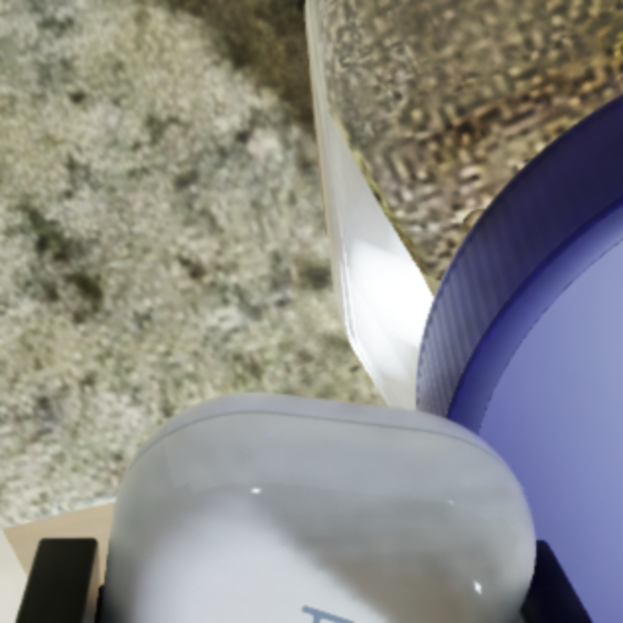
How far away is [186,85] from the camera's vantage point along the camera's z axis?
1.070ft

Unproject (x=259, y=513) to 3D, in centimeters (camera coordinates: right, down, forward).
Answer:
(-0.5, 1.9, 11.8)

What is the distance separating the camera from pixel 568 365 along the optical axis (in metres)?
0.17

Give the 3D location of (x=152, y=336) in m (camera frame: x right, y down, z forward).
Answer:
(-0.049, 0.007, 0.369)

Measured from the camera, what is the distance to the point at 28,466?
395 mm

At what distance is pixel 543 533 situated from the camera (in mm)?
184

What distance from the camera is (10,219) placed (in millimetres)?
346

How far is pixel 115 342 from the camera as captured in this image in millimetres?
370

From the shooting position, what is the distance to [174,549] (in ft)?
0.39

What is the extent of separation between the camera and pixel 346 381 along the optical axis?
0.38m

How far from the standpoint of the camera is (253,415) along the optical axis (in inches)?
4.85

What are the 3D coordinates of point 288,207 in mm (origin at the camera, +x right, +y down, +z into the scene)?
(-7, -30, 347)
